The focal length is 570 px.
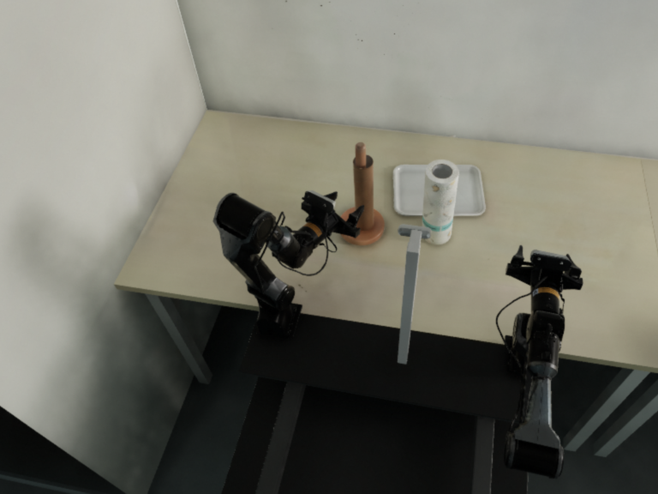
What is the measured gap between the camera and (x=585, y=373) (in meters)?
2.098

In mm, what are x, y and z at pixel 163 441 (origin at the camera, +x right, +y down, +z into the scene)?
(-572, 671, 2019)

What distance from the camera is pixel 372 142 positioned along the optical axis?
1816 millimetres

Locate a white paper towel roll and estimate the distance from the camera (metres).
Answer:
(440,197), 1.412 metres

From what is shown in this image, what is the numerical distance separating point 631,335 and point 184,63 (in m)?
1.452

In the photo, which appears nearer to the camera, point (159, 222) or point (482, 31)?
point (482, 31)

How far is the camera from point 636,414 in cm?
160.9

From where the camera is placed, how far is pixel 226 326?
231.6cm

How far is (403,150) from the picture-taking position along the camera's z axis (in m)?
1.788

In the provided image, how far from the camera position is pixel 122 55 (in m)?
1.423

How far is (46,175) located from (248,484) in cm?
79.1

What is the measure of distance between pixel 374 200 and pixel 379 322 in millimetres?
402

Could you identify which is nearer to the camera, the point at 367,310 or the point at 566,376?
the point at 367,310

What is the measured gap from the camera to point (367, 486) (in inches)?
49.67

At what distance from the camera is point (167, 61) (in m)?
1.642

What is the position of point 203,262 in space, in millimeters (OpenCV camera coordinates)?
(-340, 41, 1582)

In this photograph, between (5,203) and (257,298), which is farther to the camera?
(257,298)

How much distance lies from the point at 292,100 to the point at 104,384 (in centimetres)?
100.3
